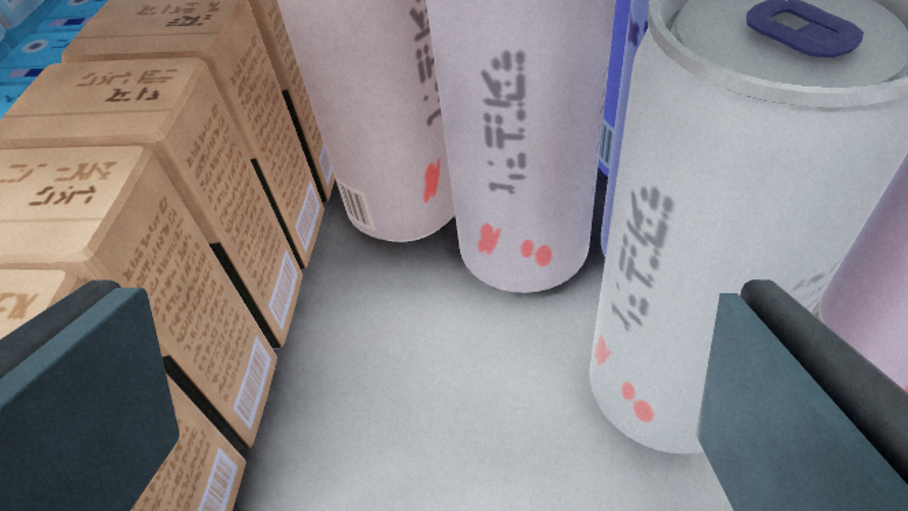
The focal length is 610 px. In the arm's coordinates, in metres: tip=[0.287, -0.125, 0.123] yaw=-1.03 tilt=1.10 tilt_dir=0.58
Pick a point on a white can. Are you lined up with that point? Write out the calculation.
White can: pixel (755, 137)
Spot straight below the gripper: below the picture
Error right in the picture ~ 0.051 m
Error up in the picture ~ 0.045 m
Picture right, in the arm's axes = (cos(yaw), sin(yaw)) = (cos(-1.03), sin(-1.03)) = (0.515, -0.857)
Picture up, in the arm's axes = (-sin(yaw), cos(yaw)) = (0.857, 0.515)
Move = error right * picture right + error up * picture up = 0.051 * (0.515, -0.857) + 0.045 * (0.857, 0.515) = (0.065, -0.021) m
New position = tip + move = (0.287, -0.125) + (0.065, -0.021) = (0.352, -0.146) m
Distance to move = sqrt(0.065**2 + (-0.021)**2) = 0.068 m
Lined up (within 0.02 m)? 0.068 >= 0.02, so no
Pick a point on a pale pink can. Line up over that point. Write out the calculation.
Pale pink can: pixel (499, 0)
Spot straight below the gripper: below the picture
Error right in the picture ~ 0.010 m
Error up in the picture ~ 0.107 m
Picture right, in the arm's axes = (cos(yaw), sin(yaw)) = (cos(-1.03), sin(-1.03)) = (0.515, -0.857)
Picture up, in the arm's axes = (-sin(yaw), cos(yaw)) = (0.857, 0.515)
Move = error right * picture right + error up * picture up = 0.010 * (0.515, -0.857) + 0.107 * (0.857, 0.515) = (0.097, 0.047) m
New position = tip + move = (0.287, -0.125) + (0.097, 0.047) = (0.384, -0.078) m
Distance to move = sqrt(0.097**2 + 0.047**2) = 0.108 m
Lined up before the move (within 0.02 m)? 0.108 >= 0.02, so no
